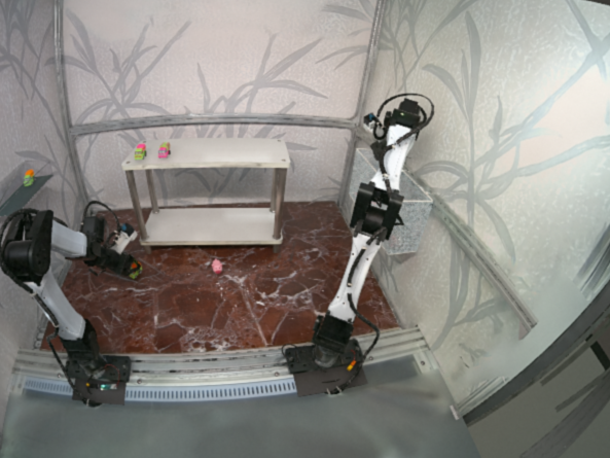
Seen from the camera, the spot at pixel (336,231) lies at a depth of 117.6 centimeters.
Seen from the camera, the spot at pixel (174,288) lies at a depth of 83.9 centimeters.
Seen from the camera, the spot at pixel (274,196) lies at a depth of 106.6 centimeters.
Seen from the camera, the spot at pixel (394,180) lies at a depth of 56.2 centimeters.
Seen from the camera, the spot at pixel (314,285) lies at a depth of 92.6 centimeters.
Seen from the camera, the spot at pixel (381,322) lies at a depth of 83.3 centimeters.
